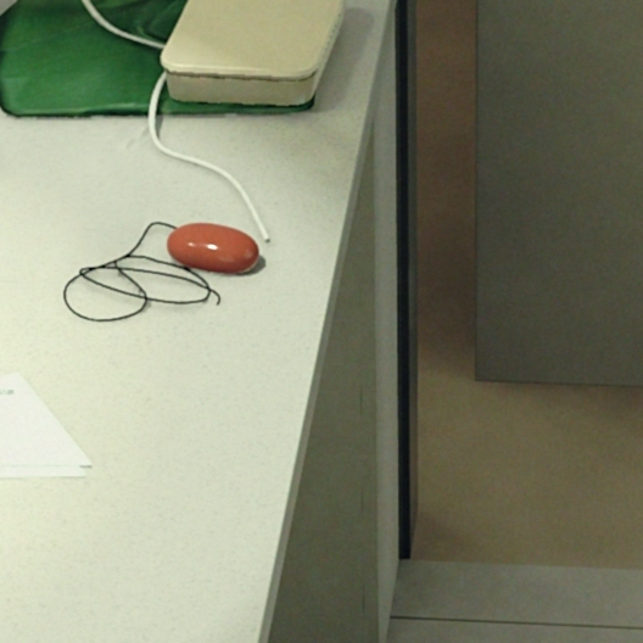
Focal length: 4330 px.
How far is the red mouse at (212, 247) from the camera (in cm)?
446.7
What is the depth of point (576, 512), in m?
5.53
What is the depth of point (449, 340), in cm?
592.2
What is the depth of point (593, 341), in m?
5.76
